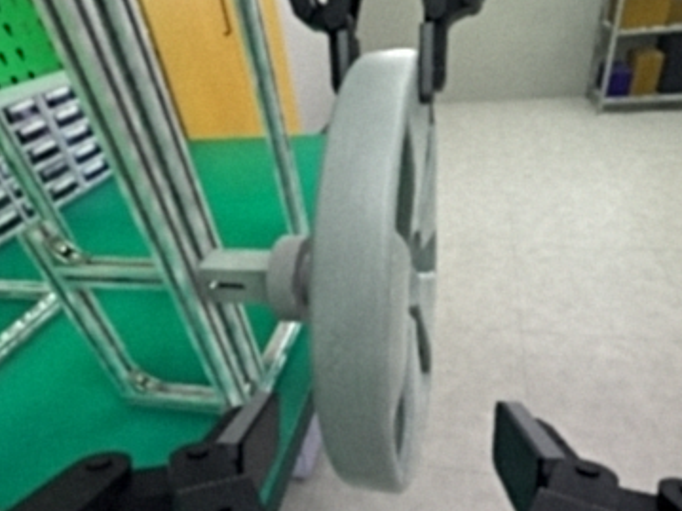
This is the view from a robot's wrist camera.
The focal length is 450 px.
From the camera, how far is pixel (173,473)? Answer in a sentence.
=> The distance from the camera to pixel (173,473) comes out to 8.9 cm.
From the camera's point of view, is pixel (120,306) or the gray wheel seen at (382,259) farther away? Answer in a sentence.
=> Of the gray wheel seen at (382,259) and pixel (120,306), the more remote from the camera is pixel (120,306).
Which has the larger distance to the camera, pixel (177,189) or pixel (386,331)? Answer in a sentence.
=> Of pixel (177,189) and pixel (386,331), the more distant from the viewpoint is pixel (177,189).
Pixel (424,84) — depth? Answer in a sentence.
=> Seen from the camera, pixel (424,84) lies at a depth of 24.3 cm.
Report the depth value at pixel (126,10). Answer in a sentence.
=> Along the camera's viewing axis, pixel (126,10) is 29.5 cm out.
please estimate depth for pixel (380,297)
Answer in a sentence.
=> The depth of pixel (380,297) is 18.3 cm.
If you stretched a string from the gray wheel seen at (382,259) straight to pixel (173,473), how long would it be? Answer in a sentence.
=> A string stretched from the gray wheel seen at (382,259) to pixel (173,473) would measure 11.5 cm.
